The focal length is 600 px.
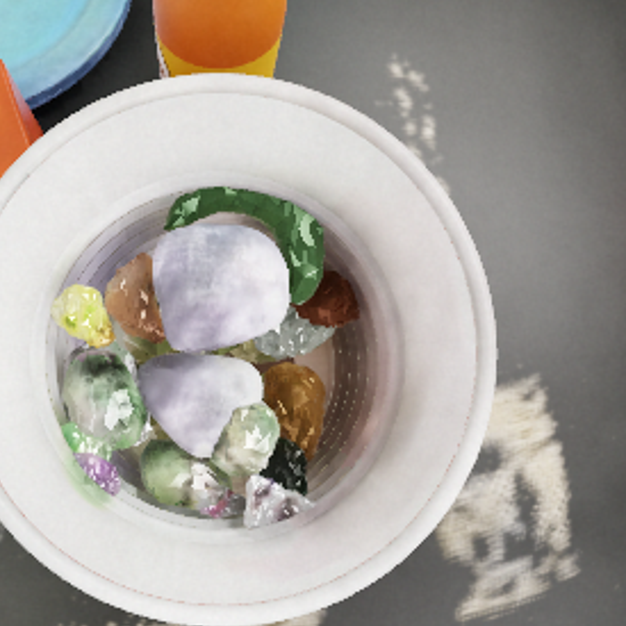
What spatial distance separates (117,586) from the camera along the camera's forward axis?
70 mm

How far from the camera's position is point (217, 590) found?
0.253ft

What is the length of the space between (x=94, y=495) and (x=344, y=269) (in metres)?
0.064

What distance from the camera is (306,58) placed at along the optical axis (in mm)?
192

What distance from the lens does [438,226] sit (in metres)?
0.086

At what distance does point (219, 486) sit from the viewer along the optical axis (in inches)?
4.03

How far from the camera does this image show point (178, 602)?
2.83 inches

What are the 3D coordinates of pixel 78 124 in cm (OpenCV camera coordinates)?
(-3.3, -2.7, 7.7)

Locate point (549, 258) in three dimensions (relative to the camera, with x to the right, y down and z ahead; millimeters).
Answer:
(83, -18, 197)

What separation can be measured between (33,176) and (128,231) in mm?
37

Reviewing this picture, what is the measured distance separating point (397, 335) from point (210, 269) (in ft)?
0.120

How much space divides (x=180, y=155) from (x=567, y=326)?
5.92 inches

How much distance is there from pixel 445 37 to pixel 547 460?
0.156 m

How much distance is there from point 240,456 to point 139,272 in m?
0.038

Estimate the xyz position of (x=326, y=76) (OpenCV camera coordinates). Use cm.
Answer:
(0.5, -8.1, 19.2)

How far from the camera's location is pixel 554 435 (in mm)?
187

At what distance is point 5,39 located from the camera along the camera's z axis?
0.166m

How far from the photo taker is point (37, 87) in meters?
0.161
